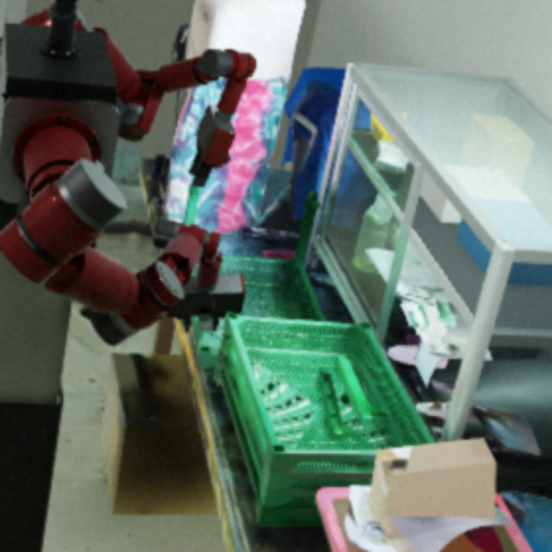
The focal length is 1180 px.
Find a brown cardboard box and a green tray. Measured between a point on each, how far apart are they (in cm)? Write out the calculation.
Brown cardboard box: pixel (460, 485), depth ≈ 183.8 cm
Green tray: pixel (326, 458), depth ≈ 190.4 cm
Offset in the image plane ≈ 20.4 cm
Depth offset = 190.4 − 183.8 = 6.6 cm
Straight-line distance = √(offset in the image plane² + depth offset²) = √(20.4² + 6.6²) = 21.4 cm
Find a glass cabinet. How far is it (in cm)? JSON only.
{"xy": [369, 146], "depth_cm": 249.4}
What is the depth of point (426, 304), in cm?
228.1
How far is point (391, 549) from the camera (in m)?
1.76
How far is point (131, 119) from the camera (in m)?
2.59
